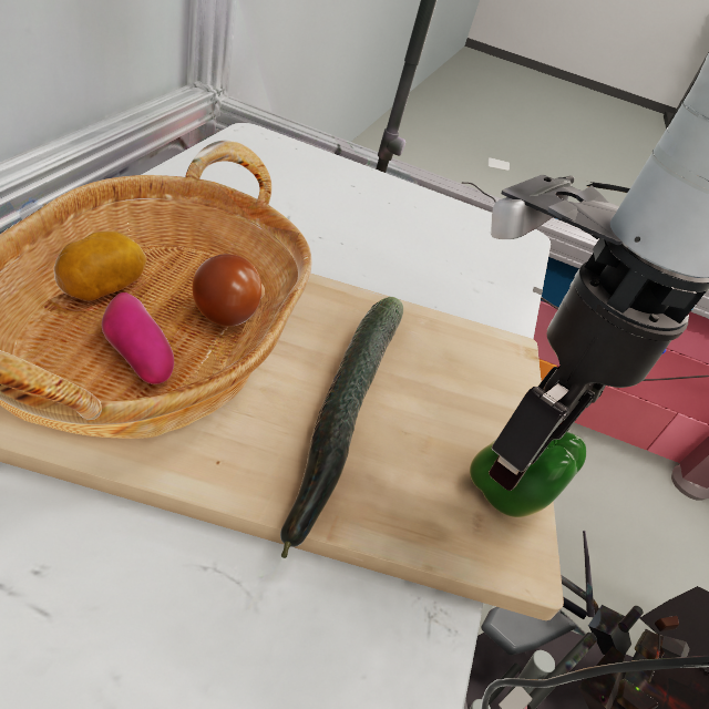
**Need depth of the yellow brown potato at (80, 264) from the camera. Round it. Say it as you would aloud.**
Twenty-two inches

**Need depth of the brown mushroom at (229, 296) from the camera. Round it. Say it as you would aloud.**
Twenty-three inches

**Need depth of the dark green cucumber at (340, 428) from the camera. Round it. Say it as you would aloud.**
Twenty inches

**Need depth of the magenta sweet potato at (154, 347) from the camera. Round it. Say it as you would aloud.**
Twenty-one inches

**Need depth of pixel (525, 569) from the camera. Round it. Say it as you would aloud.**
Nineteen inches

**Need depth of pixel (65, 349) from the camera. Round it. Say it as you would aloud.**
Twenty-one inches

